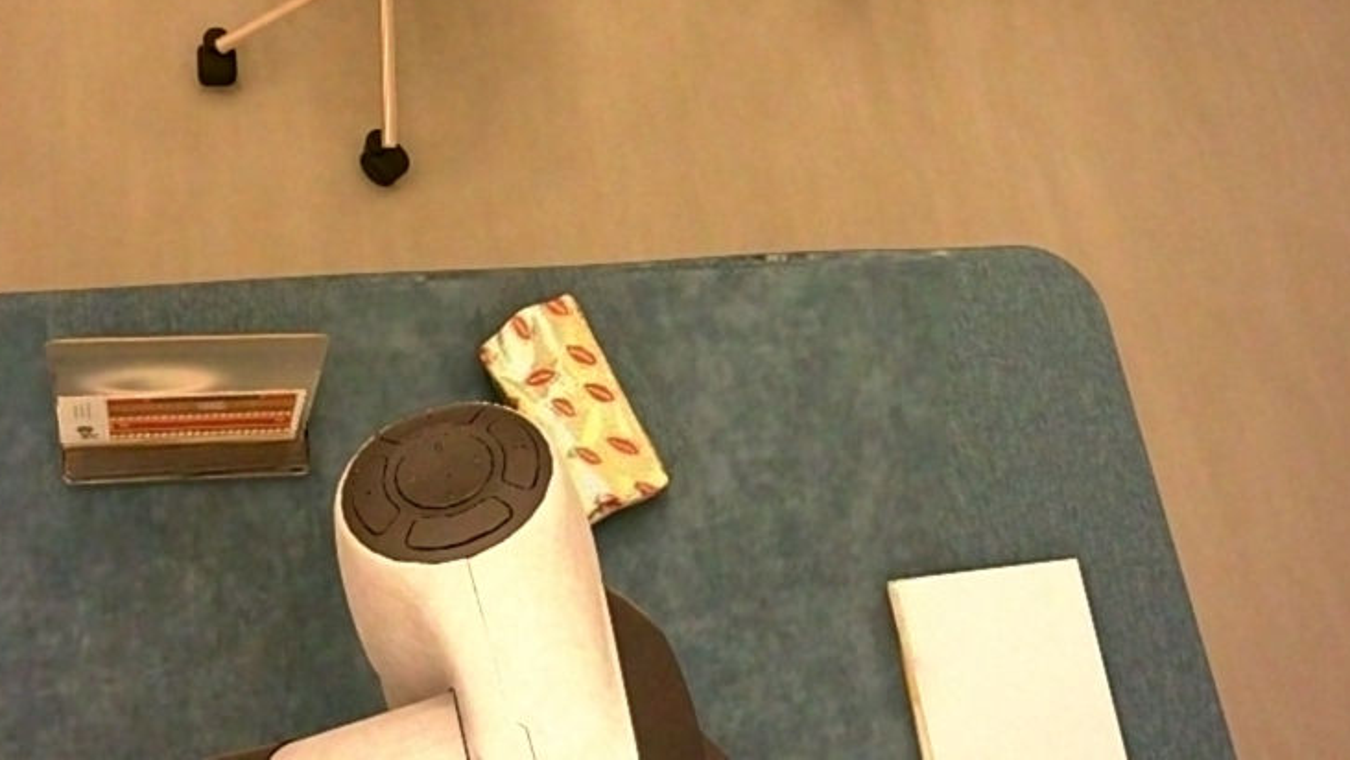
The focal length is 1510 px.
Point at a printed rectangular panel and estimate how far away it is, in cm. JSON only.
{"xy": [179, 406], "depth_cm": 89.4}
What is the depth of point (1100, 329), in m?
1.170
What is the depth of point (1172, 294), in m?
2.115
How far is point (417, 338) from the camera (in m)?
1.020
